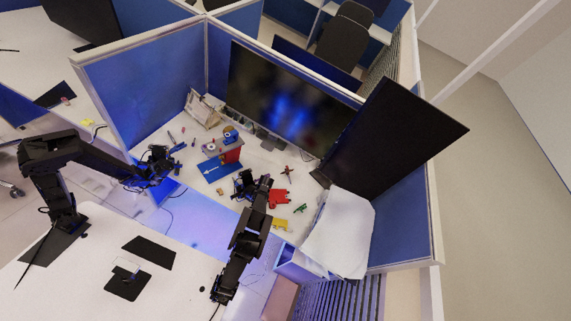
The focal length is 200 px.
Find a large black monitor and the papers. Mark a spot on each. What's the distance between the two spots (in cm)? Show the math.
Large black monitor: at (266, 105), depth ≈ 98.3 cm
Papers: at (338, 232), depth ≈ 89.4 cm
Offset across the image ≈ 69.1 cm
Depth offset = 98.3 - 89.4 = 8.9 cm
Total distance = √(offset across the image² + depth offset²) = √(69.1² + 8.9²) = 69.7 cm
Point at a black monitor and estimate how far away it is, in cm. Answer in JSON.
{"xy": [417, 131], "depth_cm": 75.6}
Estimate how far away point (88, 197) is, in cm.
141.6
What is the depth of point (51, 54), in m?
1.11
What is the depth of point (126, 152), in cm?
93.6
